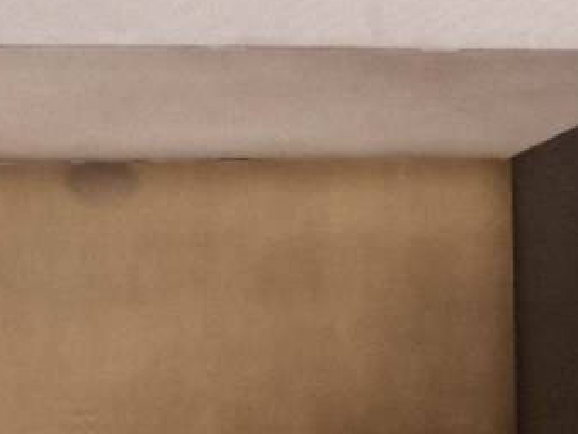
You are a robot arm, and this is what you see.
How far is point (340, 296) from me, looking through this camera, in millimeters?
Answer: 203 millimeters
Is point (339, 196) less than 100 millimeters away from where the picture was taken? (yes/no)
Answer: no
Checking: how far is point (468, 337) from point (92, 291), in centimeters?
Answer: 7.7 centimeters
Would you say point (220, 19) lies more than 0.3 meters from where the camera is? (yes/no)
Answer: no
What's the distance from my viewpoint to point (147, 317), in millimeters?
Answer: 201 millimeters
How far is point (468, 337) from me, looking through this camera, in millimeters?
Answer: 203 millimeters
